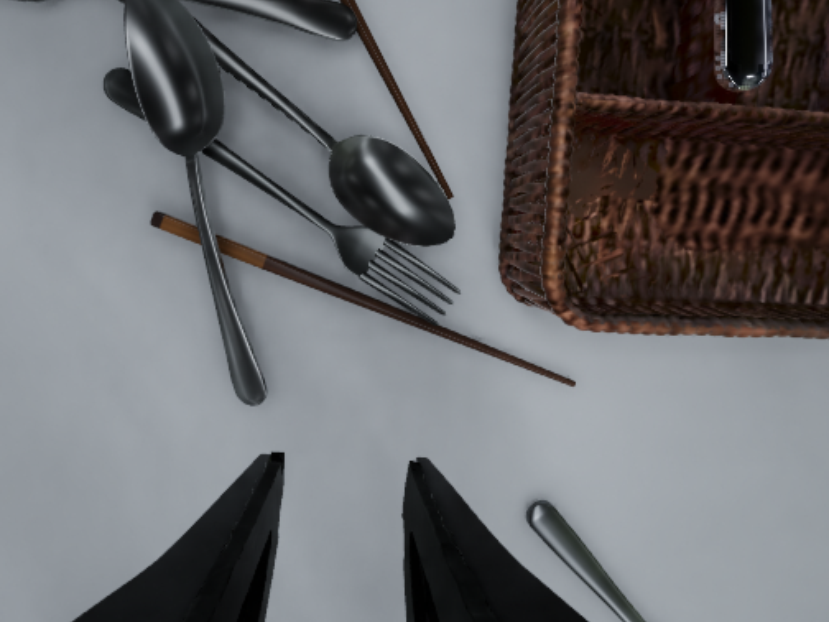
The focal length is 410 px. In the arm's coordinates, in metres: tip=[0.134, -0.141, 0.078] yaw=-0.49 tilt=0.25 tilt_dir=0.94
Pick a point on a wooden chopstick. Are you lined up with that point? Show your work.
Wooden chopstick: at (255, 254)
Going straight down, the gripper lands at: (341, 339)
Error right in the picture ≈ -0.044 m
Error up in the picture ≈ 0.041 m
Picture right, in the arm's axes = (cos(yaw), sin(yaw)) = (cos(-0.49), sin(-0.49)) = (0.882, -0.471)
Picture up, in the arm's axes = (-sin(yaw), cos(yaw)) = (0.471, 0.882)
Move = error right × picture right + error up × picture up = -0.044 × (0.882, -0.471) + 0.041 × (0.471, 0.882) = (-0.019, 0.057) m
Target = tip + move = (0.134, -0.141) + (-0.019, 0.057) = (0.115, -0.084) m
Distance to move = √((-0.019)² + 0.057²) = 0.060 m
Lined up (within 0.02 m)? 0.060 ≥ 0.02, so no
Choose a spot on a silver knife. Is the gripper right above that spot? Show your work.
Silver knife: at (731, 66)
Going straight down, the gripper lands at: (341, 339)
Error right in the picture ≈ 0.117 m
Error up in the picture ≈ 0.114 m
Picture right, in the arm's axes = (cos(yaw), sin(yaw)) = (cos(-0.49), sin(-0.49)) = (0.882, -0.471)
Picture up, in the arm's axes = (-sin(yaw), cos(yaw)) = (0.471, 0.882)
Move = error right × picture right + error up × picture up = 0.117 × (0.882, -0.471) + 0.114 × (0.471, 0.882) = (0.157, 0.045) m
Target = tip + move = (0.134, -0.141) + (0.157, 0.045) = (0.291, -0.096) m
Distance to move = √(0.157² + 0.045²) = 0.163 m
Lined up (within 0.02 m)? 0.163 ≥ 0.02, so no
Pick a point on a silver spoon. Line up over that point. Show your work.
Silver spoon: at (170, 33)
Going straight down, the gripper lands at: (341, 339)
Error right in the picture ≈ -0.081 m
Error up in the picture ≈ 0.135 m
Picture right, in the arm's axes = (cos(yaw), sin(yaw)) = (cos(-0.49), sin(-0.49)) = (0.882, -0.471)
Picture up, in the arm's axes = (-sin(yaw), cos(yaw)) = (0.471, 0.882)
Move = error right × picture right + error up × picture up = -0.081 × (0.882, -0.471) + 0.135 × (0.471, 0.882) = (-0.008, 0.157) m
Target = tip + move = (0.134, -0.141) + (-0.008, 0.157) = (0.126, 0.016) m
Distance to move = √((-0.008)² + 0.157²) = 0.157 m
Lined up to begin with (within 0.02 m)? 0.157 ≥ 0.02, so no
